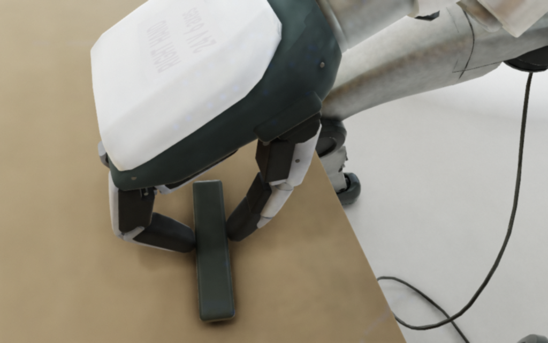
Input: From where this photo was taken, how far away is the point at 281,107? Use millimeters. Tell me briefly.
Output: Around 179mm.
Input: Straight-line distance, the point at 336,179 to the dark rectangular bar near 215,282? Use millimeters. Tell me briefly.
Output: 535mm
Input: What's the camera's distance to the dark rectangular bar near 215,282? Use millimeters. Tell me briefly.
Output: Maybe 239mm.
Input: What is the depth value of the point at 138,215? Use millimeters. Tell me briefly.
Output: That's 208mm.
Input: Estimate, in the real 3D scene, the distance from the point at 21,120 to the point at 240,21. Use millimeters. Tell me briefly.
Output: My estimate is 211mm.
